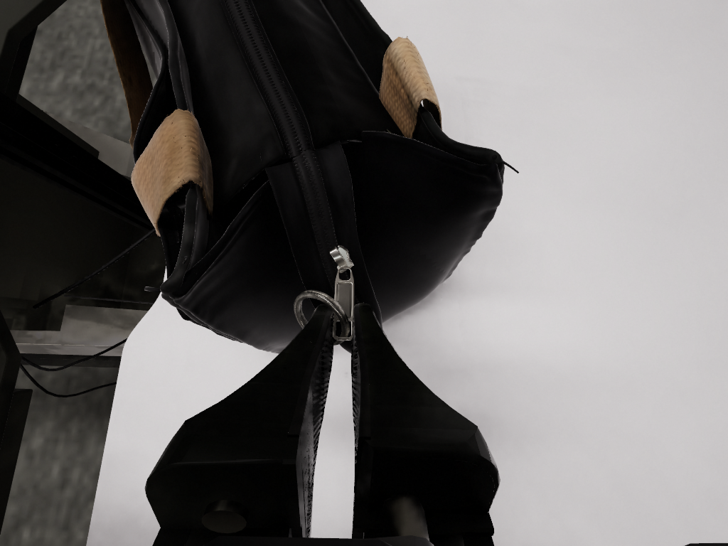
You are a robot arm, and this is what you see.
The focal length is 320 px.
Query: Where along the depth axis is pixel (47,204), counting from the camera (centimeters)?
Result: 56.5 cm
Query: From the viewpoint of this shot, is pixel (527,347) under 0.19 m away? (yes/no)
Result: no
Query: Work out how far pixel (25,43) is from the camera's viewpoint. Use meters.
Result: 0.367 m
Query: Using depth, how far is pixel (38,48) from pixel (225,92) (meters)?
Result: 1.758 m
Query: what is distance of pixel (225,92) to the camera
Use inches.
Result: 4.5 in
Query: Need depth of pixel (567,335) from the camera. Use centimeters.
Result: 27.6 cm
